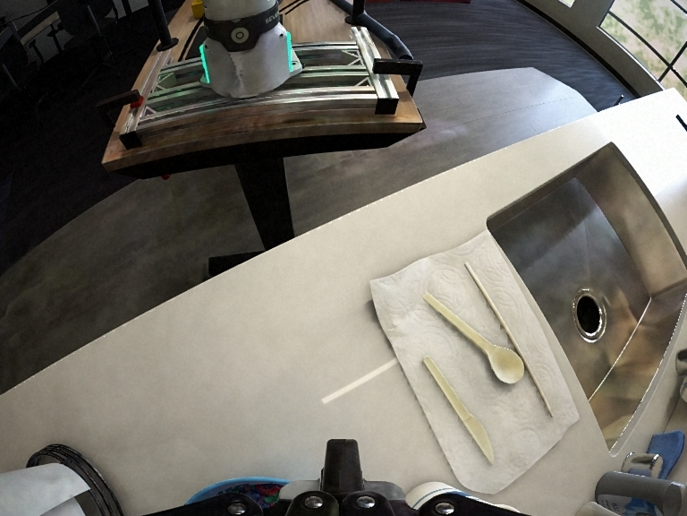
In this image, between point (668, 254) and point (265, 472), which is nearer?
point (265, 472)

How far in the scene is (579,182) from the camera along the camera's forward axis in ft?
2.145

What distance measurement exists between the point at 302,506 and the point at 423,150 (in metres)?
1.688

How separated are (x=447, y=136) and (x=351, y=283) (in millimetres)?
1612

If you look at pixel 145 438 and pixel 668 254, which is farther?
pixel 668 254

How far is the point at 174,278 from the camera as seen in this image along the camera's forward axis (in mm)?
1179

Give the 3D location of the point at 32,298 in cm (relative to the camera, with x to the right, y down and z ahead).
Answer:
(-172.6, 22.6, 104.4)

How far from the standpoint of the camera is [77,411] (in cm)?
22.9

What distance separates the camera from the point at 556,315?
501 mm

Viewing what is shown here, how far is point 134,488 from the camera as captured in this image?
207 millimetres

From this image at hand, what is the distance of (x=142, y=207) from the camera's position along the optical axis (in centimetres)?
130.2

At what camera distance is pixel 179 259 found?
1214 millimetres

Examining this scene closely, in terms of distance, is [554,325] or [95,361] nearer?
[95,361]

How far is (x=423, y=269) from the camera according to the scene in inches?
12.76

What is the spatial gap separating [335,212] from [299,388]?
44.47 inches

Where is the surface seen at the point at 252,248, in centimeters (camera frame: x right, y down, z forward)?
(-38.7, -4.0, 125.9)

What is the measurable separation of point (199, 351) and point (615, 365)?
0.784 metres
